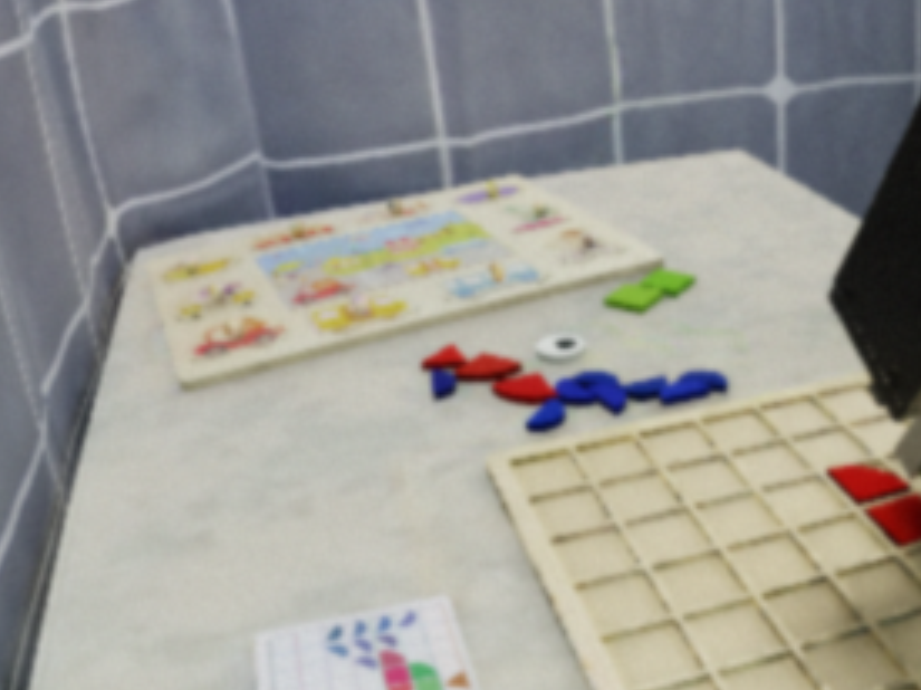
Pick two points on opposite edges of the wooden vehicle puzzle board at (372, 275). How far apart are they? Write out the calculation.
Real size ≈ 29.1 cm
Edge pixels: (164, 327), (599, 219)
Apparent size = sqrt((599 - 164)^2 + (327 - 219)^2) = 448 px
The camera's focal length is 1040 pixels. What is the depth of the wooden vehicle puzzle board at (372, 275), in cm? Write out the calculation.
Depth = focal length * real size / apparent size = 1040 * 29.1 / 448 = 67.6 cm
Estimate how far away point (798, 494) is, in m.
0.39
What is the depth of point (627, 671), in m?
0.32
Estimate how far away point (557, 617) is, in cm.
34.5
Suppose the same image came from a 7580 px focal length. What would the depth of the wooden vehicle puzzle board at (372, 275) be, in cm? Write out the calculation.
Depth = focal length * real size / apparent size = 7580 * 29.1 / 448 = 492.4 cm
